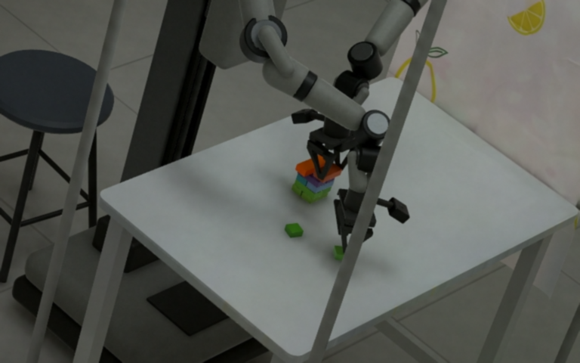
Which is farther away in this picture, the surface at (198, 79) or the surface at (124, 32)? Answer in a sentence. The farther one is the surface at (124, 32).
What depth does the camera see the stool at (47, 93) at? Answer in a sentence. It's 5.13 meters away.
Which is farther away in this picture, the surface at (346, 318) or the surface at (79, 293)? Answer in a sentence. The surface at (79, 293) is further away.
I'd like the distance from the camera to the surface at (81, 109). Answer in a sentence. The camera is 5.11 meters from the surface at (81, 109).
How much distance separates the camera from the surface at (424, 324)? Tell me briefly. Roughly 5.55 meters.
